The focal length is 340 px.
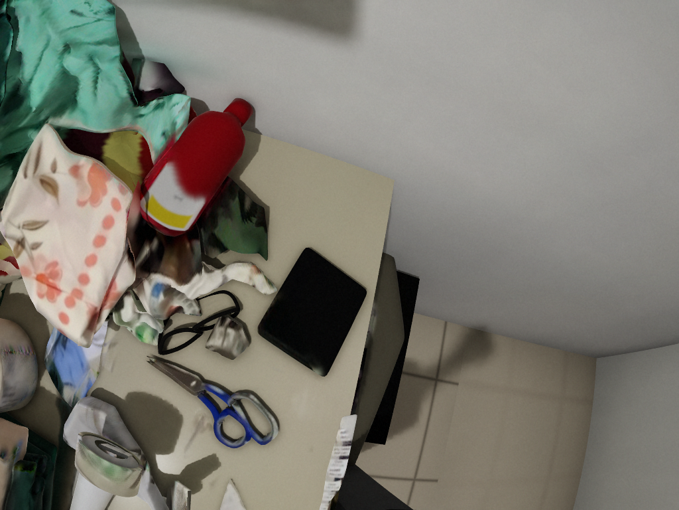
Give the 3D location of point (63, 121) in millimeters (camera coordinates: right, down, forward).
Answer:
(-330, -159, 296)

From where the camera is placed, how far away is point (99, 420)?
0.315m

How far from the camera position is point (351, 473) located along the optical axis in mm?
695

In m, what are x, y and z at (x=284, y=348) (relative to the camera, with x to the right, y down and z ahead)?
(-0.073, 0.124, 0.439)

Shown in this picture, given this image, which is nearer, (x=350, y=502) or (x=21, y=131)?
(x=21, y=131)

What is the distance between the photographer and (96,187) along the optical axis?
0.317 metres

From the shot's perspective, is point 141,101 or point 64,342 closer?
point 64,342

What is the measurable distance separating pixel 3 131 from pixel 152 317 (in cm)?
29.7

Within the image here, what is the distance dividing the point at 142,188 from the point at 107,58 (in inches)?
7.36

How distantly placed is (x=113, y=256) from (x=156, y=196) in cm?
8.8

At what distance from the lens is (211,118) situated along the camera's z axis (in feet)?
1.351

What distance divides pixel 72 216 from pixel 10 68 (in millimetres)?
193

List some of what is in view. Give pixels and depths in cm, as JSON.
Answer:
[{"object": "crumpled grey chunk", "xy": [230, 333], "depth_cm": 41.8}, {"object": "white cloth", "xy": [79, 199], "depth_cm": 31.0}, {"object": "red bottle", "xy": [168, 202], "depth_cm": 37.0}, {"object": "brown cloth scrap", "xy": [152, 261], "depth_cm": 39.2}, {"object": "white tape dispenser", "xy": [91, 431], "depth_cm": 30.5}, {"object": "flat black slab", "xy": [314, 305], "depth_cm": 46.8}]

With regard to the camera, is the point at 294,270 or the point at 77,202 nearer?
the point at 77,202

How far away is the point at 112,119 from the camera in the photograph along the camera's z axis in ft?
1.170

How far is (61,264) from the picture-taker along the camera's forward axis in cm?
30.4

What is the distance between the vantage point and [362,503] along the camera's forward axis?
0.501 meters

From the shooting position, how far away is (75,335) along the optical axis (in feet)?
1.021
